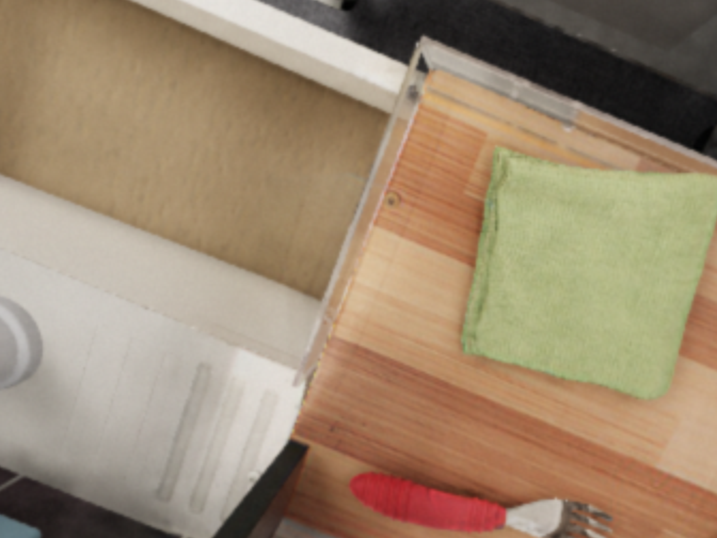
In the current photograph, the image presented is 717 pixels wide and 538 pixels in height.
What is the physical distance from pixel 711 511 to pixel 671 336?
4.03 inches

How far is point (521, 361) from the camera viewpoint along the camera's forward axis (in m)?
0.184

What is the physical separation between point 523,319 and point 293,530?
0.168 metres

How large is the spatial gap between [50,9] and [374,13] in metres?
0.485

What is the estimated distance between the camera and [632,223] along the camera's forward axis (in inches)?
6.24

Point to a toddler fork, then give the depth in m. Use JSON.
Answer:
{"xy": [551, 517], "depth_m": 0.197}

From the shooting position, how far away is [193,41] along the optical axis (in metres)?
0.326

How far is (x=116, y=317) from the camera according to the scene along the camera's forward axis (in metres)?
0.255

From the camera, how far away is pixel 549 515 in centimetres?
19.7

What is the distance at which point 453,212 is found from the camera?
0.192m

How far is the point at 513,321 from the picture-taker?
180 mm

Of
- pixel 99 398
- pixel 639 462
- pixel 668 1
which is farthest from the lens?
pixel 668 1

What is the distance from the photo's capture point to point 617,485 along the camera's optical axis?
0.186 m

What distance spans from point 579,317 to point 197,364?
0.195 m

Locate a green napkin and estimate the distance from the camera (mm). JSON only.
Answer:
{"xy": [543, 291], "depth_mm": 176}

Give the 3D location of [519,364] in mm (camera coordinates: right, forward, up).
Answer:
(81, 184, -46)

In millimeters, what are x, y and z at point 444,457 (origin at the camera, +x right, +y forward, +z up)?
(51, 213, -99)

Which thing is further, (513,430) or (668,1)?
(668,1)
